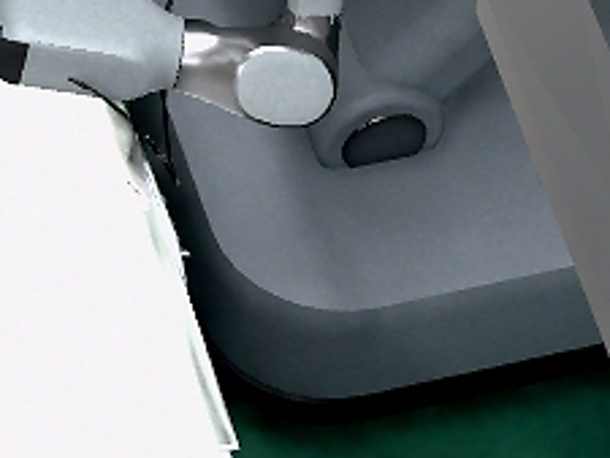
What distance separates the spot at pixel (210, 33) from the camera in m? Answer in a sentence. The distance between the lens and the spot at pixel (210, 33) is 4.19 metres.
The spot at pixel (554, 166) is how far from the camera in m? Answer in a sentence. The spot at pixel (554, 166) has a depth from the camera of 2.56 metres.
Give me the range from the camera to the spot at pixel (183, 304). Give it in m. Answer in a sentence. The camera is separated from the spot at pixel (183, 304) by 4.24 metres.
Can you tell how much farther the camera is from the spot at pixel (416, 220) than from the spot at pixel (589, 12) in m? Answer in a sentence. The depth of the spot at pixel (416, 220) exceeds that of the spot at pixel (589, 12) by 2.20 metres.
